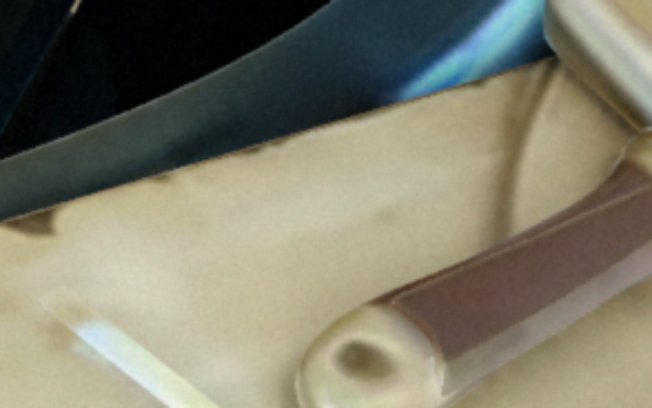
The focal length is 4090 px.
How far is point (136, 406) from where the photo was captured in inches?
28.04

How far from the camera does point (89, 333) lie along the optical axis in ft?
2.361

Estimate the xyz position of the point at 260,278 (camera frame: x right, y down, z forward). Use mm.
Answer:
(-12, 13, 736)

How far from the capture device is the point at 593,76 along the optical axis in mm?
770

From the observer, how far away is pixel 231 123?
2.576ft

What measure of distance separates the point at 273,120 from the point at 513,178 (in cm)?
5.3

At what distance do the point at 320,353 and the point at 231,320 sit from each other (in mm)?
28

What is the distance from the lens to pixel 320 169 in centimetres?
75.6

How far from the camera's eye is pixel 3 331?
72.1cm

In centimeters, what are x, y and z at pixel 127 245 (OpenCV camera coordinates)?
(-3.6, 0.7, 73.8)

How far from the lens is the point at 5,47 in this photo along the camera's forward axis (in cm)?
104.3

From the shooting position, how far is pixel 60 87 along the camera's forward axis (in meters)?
1.053

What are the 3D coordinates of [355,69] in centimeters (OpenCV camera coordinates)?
(0.6, -2.6, 78.6)

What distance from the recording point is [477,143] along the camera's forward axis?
76.5cm
